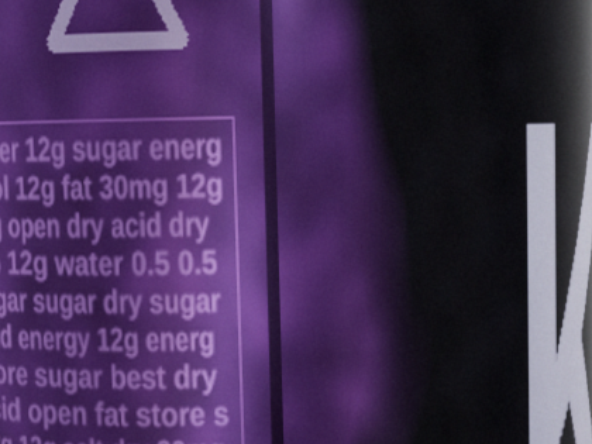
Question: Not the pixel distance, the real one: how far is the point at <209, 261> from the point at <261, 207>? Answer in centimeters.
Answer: 0.4 cm

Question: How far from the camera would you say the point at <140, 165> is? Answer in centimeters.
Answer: 7.1 cm

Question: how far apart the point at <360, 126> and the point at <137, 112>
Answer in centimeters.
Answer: 1.3 cm

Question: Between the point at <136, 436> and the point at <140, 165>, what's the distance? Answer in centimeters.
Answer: 1.6 cm

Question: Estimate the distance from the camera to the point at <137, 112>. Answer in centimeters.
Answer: 7.1 cm

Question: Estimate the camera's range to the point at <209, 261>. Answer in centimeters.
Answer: 7.1 cm

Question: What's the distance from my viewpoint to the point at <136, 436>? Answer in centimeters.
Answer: 7.2 cm

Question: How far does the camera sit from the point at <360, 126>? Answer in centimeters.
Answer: 7.2 cm

